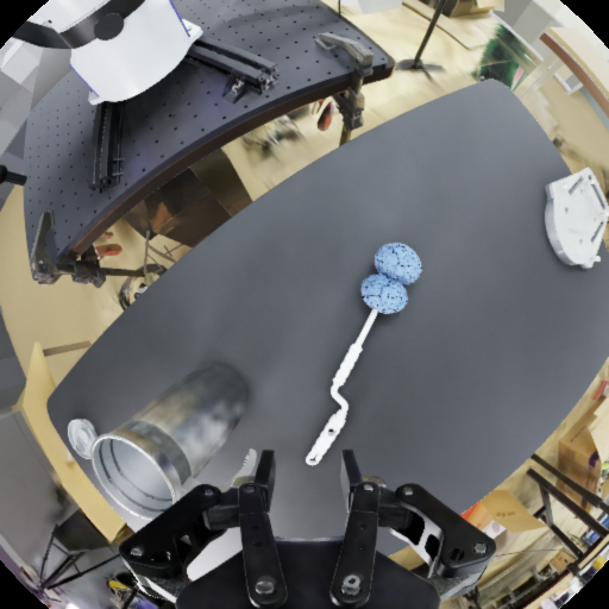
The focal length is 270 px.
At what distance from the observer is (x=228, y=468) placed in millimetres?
380

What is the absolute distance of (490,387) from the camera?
0.363 meters

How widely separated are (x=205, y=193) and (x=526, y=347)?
0.869 m

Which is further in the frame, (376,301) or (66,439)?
(66,439)

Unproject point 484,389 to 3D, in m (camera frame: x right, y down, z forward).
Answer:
(0.293, 0.138, 0.364)

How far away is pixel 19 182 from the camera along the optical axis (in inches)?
10.78

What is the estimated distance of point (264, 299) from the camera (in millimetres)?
373

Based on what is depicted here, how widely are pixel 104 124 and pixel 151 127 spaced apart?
3.39 inches

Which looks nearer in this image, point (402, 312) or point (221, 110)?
point (221, 110)

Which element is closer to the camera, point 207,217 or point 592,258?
point 592,258

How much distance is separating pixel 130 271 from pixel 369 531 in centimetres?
55.1

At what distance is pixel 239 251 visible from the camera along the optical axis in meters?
0.373

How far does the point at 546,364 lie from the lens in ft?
1.174

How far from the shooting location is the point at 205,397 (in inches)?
10.25

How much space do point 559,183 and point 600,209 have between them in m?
0.166

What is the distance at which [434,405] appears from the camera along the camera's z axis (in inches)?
14.46

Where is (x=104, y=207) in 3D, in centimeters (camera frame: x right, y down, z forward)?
(-26.3, -12.7, 27.7)
